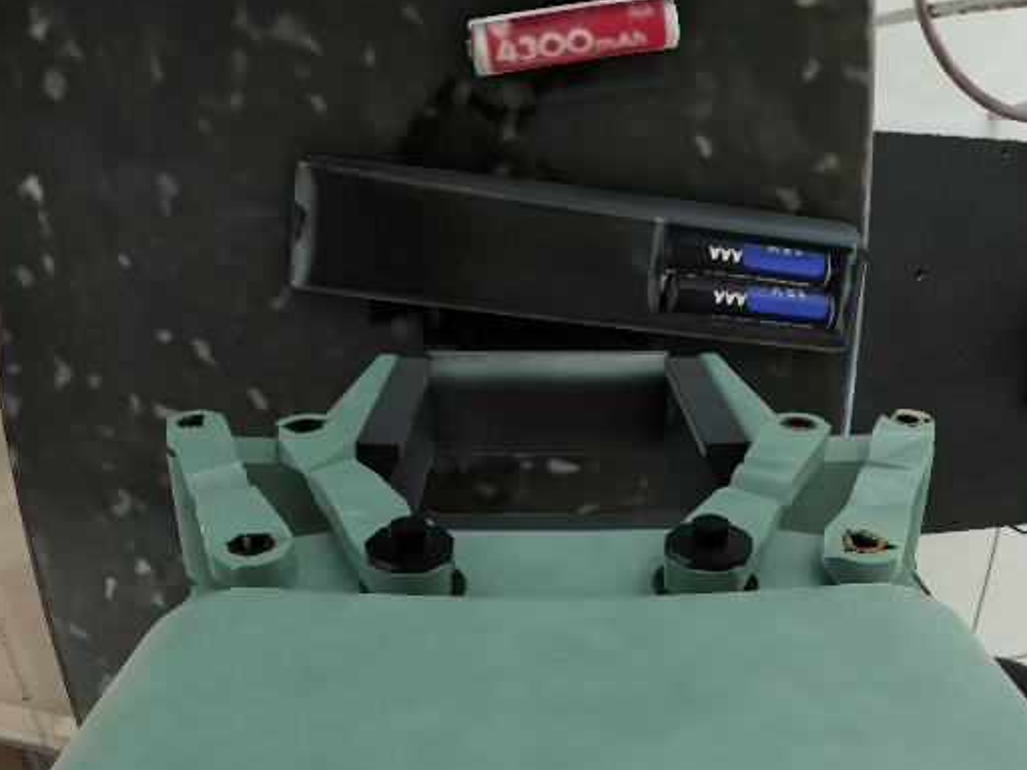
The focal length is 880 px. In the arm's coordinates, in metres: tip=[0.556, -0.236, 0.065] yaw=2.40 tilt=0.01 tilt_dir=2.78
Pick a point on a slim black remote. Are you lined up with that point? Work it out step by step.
Slim black remote: at (426, 227)
Where the gripper would land: (544, 350)
Gap right in the picture ≈ -0.030 m
Gap up in the picture ≈ 0.035 m
Picture right, in the arm's axes = (cos(yaw), sin(yaw)) = (cos(2.40), sin(2.40)) = (-0.737, 0.675)
Picture up, in the arm's axes = (-sin(yaw), cos(yaw)) = (-0.675, -0.737)
Move = gap right × picture right + gap up × picture up = -0.030 × (-0.737, 0.675) + 0.035 × (-0.675, -0.737) = (-0.002, -0.046) m
New position = tip + move = (0.556, -0.236) + (-0.002, -0.046) = (0.554, -0.282) m
Distance to move = √((-0.002)² + (-0.046)²) = 0.046 m
Lined up (within 0.02 m)? 0.046 ≥ 0.02, so no
